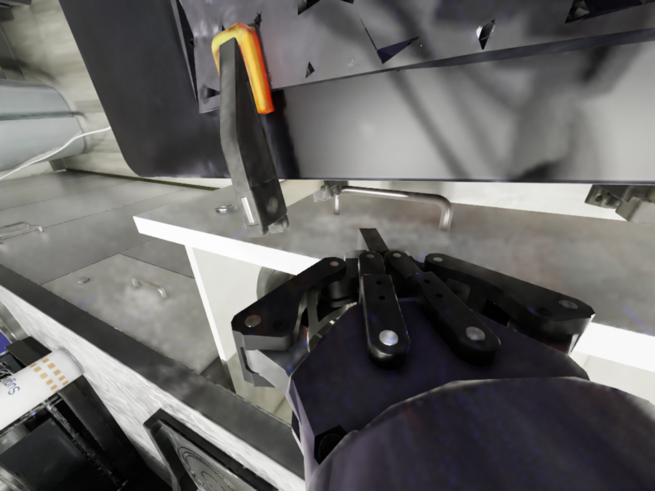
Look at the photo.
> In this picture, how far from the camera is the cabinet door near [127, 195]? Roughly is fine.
127 centimeters
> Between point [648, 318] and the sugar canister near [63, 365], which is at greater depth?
the sugar canister near [63, 365]
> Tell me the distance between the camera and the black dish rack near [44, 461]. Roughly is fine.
53 centimeters
